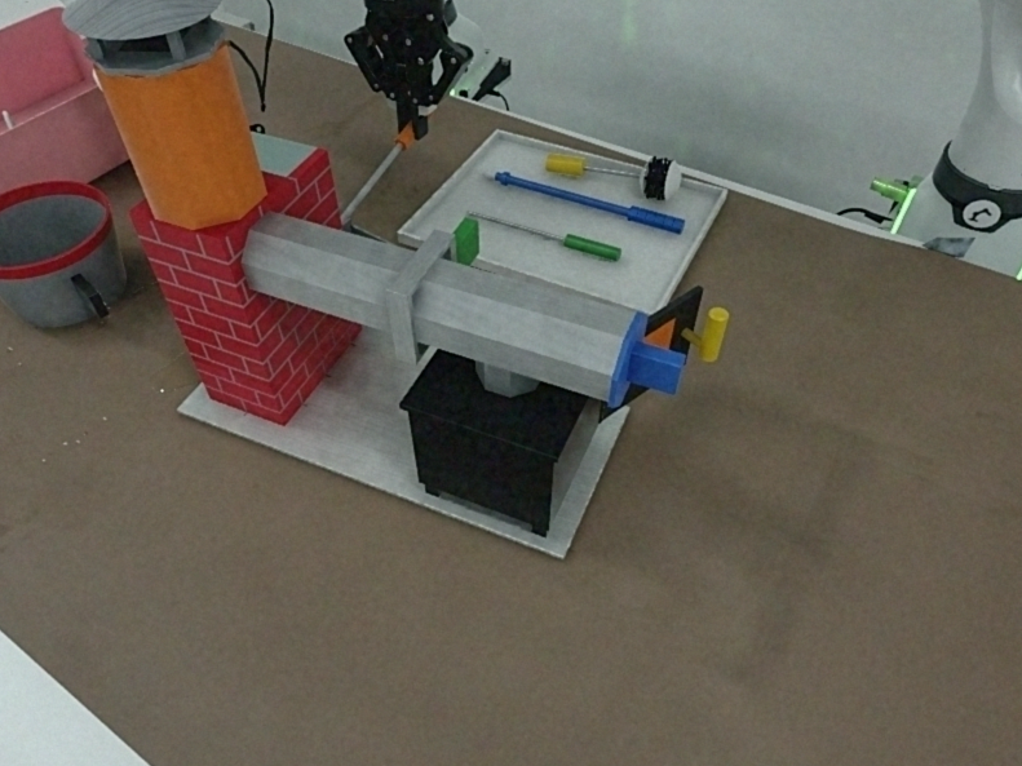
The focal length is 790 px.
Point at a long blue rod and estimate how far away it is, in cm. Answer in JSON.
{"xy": [672, 226], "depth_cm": 83.5}
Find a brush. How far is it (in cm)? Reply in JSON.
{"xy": [666, 178], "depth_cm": 86.2}
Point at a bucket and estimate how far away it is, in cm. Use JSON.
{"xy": [51, 262], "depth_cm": 70.9}
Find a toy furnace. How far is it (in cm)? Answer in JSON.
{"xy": [306, 357], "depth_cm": 67.6}
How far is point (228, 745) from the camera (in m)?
0.509
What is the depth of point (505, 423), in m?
0.529
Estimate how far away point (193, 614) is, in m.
0.571
